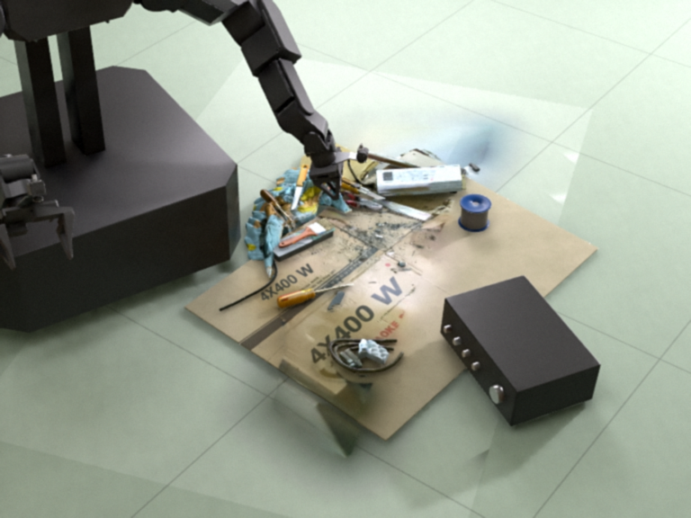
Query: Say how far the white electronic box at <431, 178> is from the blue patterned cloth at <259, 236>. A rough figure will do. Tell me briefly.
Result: Somewhere around 0.5 m.
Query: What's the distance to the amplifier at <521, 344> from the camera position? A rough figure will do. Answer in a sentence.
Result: That's 2.5 m.
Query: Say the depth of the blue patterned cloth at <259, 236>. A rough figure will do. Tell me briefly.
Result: 3.0 m, roughly.
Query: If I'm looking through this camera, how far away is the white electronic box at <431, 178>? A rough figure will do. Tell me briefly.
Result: Depth: 3.1 m.
